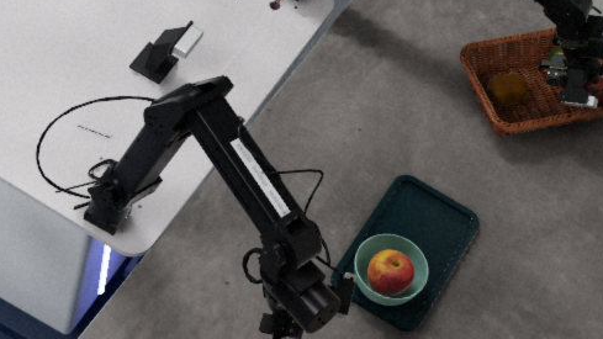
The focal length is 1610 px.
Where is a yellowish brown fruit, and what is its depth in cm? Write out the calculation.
Pixel: (498, 89)
Opposite edges: (488, 94), (526, 85)
Size in pixels = sqrt((526 - 488)^2 + (94 - 85)^2) = 39 px
Real size ≈ 7.0 cm
Distance = focal length * real size / size in pixels = 1610 * 7.0 / 39 = 289.0 cm
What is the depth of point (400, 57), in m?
2.910
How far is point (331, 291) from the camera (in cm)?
216.9
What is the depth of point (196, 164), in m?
2.632
